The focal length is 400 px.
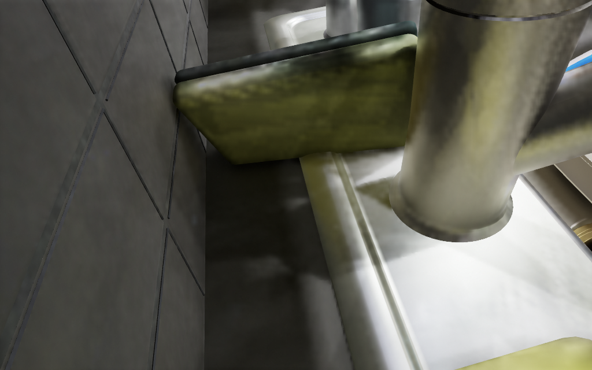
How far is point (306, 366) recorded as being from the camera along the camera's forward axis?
0.470 feet

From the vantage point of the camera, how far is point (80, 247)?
8.0cm

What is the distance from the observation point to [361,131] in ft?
0.67

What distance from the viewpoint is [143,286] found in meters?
0.11

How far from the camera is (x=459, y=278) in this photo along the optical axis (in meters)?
0.16

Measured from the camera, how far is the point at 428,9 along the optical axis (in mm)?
124

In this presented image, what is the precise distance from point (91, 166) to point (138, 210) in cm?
2.6

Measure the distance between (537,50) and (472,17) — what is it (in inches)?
0.82

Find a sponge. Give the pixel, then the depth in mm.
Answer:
(256, 111), 185 mm

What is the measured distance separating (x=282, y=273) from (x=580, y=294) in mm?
114

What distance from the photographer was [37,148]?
7.2 centimetres

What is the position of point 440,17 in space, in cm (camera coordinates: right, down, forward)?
(4.4, -5.1, 12.0)

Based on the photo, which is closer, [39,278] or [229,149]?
[39,278]

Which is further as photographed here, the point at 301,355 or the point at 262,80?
the point at 262,80

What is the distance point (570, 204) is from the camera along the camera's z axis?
1.119 ft

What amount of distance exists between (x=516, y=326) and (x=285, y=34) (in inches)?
11.14

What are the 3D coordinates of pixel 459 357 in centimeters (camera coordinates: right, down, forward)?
(5.6, 5.9, 13.6)

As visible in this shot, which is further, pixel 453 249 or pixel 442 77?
pixel 453 249
